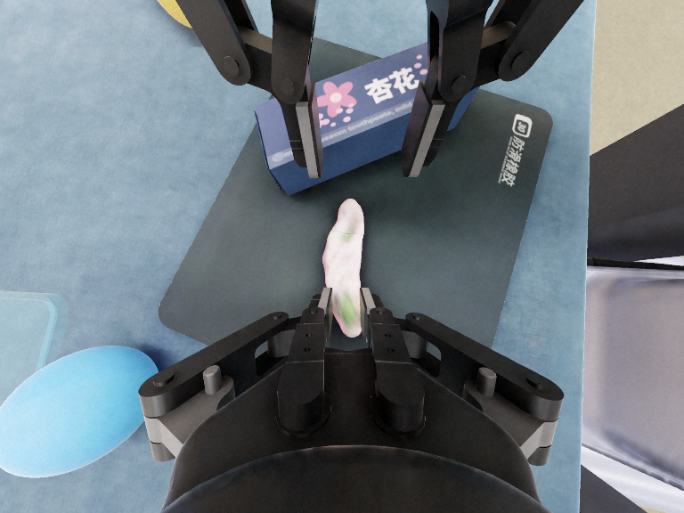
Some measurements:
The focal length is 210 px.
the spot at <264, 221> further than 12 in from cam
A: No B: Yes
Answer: A
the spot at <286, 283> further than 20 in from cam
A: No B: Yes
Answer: A
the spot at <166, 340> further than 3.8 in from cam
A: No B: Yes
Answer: B
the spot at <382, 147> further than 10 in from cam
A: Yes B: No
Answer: B
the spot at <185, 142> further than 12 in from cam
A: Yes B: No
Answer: B
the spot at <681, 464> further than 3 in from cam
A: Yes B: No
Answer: A
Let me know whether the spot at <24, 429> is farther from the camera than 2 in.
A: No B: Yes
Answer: B
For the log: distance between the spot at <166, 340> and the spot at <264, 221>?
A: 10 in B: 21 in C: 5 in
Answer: C
